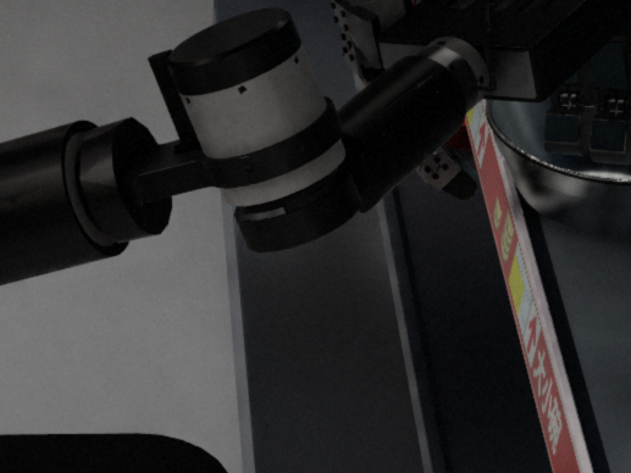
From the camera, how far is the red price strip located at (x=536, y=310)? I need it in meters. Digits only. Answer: 1.48
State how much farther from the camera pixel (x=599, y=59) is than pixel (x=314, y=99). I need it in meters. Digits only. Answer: 0.29
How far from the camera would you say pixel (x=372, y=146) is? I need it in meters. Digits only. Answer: 1.29
